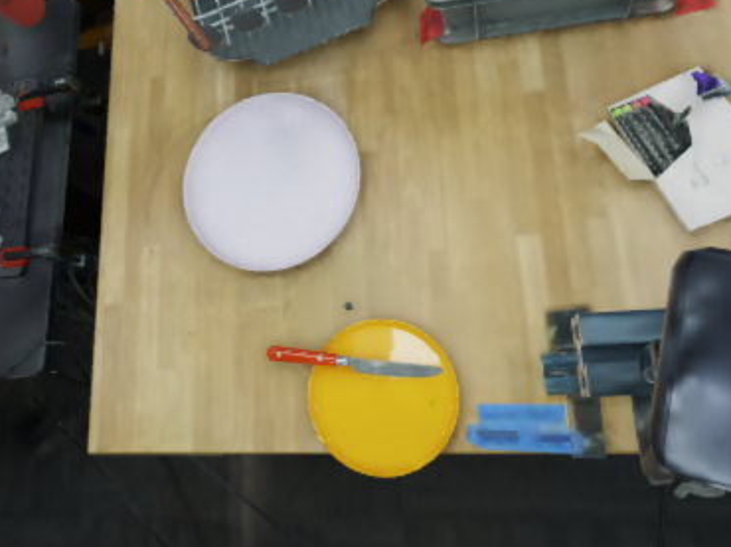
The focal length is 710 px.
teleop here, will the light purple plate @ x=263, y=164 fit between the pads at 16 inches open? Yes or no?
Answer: Yes.
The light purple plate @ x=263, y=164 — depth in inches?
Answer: ~37.9 inches.
